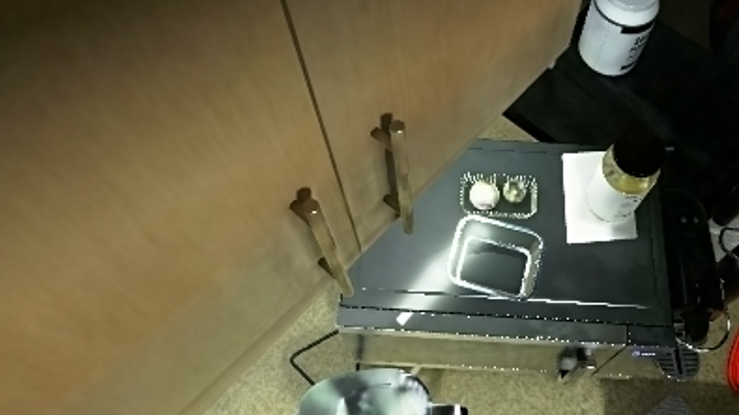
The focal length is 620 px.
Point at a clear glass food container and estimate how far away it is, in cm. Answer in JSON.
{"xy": [515, 255], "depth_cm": 99.8}
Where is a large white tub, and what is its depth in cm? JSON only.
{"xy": [608, 45], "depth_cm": 146.0}
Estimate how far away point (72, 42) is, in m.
0.25
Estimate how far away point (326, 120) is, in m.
0.45
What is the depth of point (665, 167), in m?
1.45
